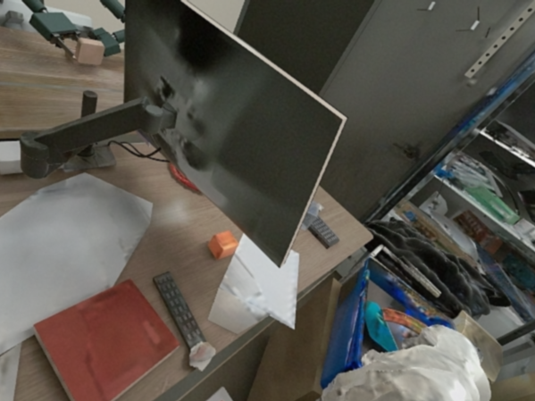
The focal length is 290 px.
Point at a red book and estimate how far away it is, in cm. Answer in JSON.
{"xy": [87, 332], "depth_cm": 51.6}
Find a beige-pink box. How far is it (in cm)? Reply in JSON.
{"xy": [88, 51], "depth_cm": 113.9}
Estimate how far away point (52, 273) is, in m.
0.596
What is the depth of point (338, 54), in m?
2.280
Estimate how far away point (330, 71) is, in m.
2.354
